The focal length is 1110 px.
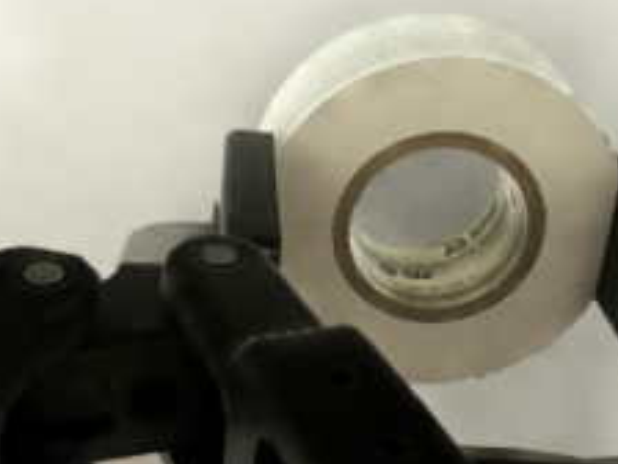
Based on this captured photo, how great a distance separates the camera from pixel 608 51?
0.692 feet

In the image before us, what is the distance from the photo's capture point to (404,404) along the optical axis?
0.300 ft

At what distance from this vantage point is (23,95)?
209 millimetres

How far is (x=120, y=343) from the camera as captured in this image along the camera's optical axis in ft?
0.372

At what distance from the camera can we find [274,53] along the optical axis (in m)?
0.208

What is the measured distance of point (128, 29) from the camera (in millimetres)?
204

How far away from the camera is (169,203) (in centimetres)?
22.1

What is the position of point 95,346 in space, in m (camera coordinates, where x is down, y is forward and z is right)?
(0.012, 0.112, -0.022)

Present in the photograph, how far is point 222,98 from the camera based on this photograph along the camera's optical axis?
0.694ft

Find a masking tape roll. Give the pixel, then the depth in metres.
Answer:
[368,283], 0.167 metres
